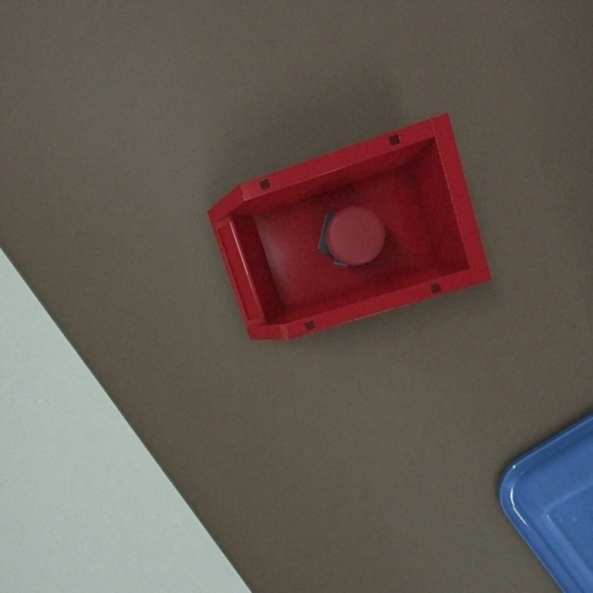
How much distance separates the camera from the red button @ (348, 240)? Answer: 9.4 inches.
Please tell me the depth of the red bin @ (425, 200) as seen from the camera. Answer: 11.0 inches.
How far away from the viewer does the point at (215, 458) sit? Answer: 13.5 inches.
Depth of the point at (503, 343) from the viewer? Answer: 12.3 inches.
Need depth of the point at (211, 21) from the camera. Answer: 11.7 inches.
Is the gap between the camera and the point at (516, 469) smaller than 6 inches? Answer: No.
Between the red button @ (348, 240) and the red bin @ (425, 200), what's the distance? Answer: 3.4 inches.
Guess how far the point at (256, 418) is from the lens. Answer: 13.2 inches.
